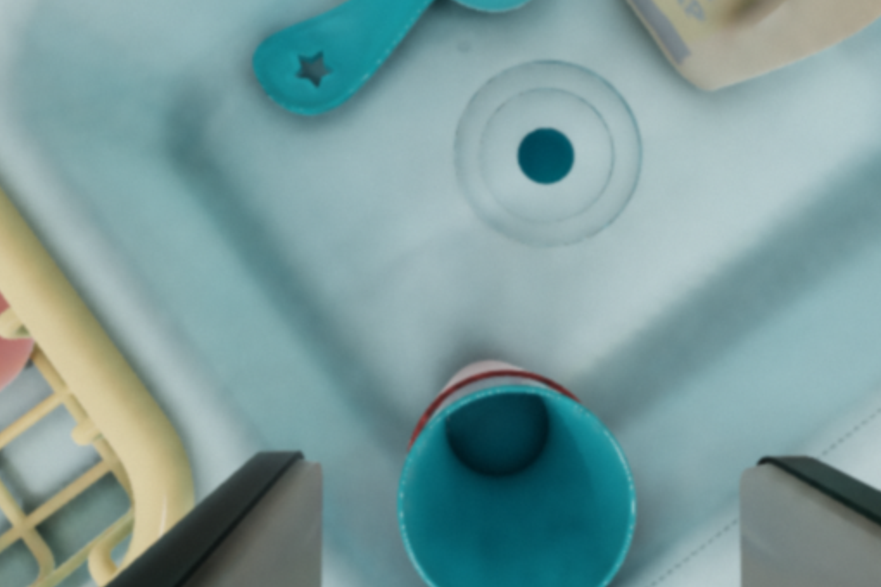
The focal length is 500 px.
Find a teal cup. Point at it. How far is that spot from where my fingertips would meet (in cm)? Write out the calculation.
Where the fingertips would meet: pixel (526, 570), depth ≈ 6.3 cm
Teal cup: pixel (500, 491), depth ≈ 12.9 cm
Ahead = object depth − fingertip depth = 12.9 − 6.3 = 6.6 cm
Right of the fingertips ≈ 0.2 cm
Down from the fingertips ≈ 1.9 cm
Distance = √(ahead² + right² + down²) = √(6.6² + 0.2² + 1.9²) = 6.9 cm
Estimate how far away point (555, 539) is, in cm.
10.4
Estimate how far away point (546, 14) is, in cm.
15.9
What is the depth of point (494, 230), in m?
0.157
